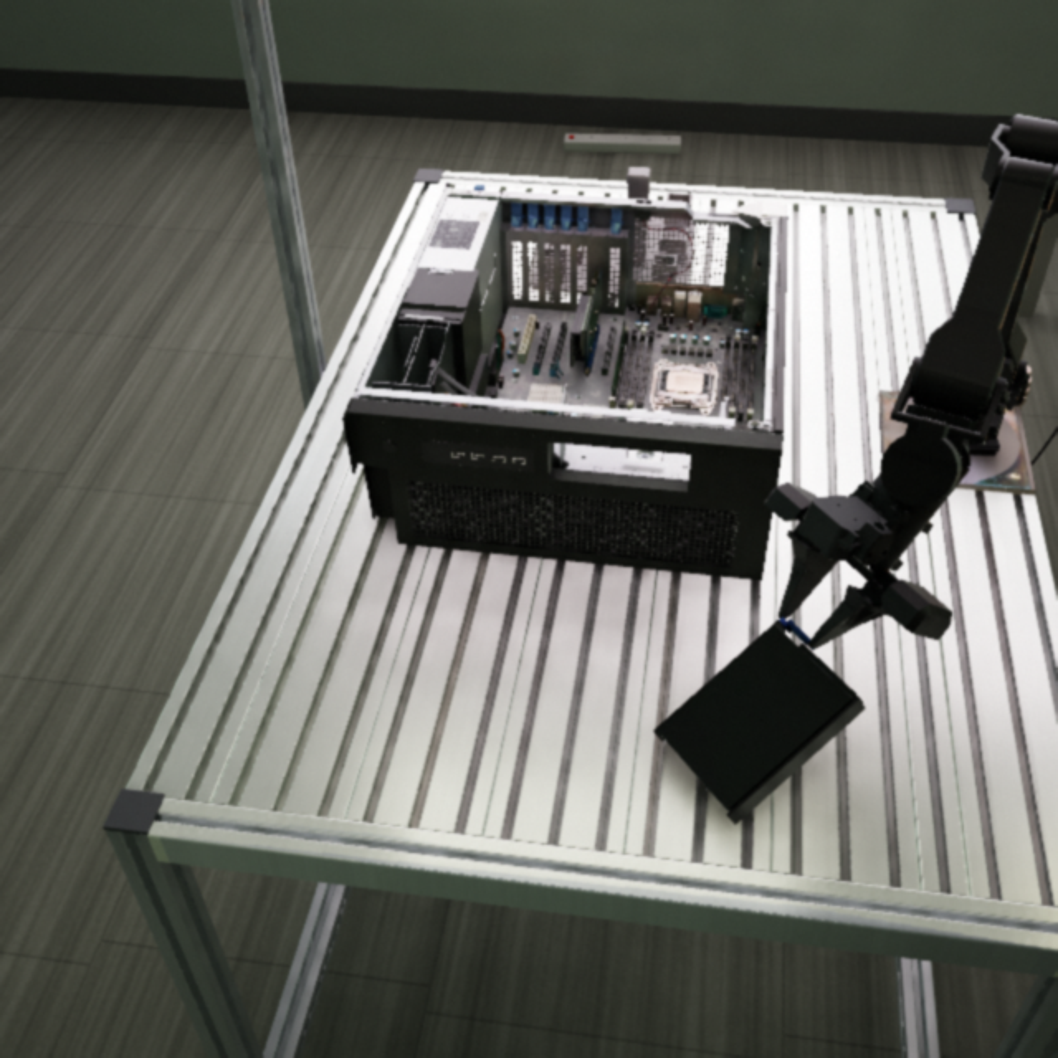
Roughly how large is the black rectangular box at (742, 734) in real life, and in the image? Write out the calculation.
True size ≈ 14.5 cm
Edges: (697, 775), (823, 662)
Size in the image = √((823 − 697)² + (775 − 662)²) = 169 px
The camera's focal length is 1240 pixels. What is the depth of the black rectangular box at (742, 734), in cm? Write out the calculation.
Depth = focal length × true size ÷ size in the image = 1240 × 14.5 ÷ 169 = 106.4 cm
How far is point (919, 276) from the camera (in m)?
1.667
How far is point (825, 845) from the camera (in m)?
1.038
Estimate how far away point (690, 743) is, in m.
1.079
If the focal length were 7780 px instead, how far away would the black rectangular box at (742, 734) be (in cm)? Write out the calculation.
Depth = focal length × true size ÷ size in the image = 7780 × 14.5 ÷ 169 = 667.5 cm
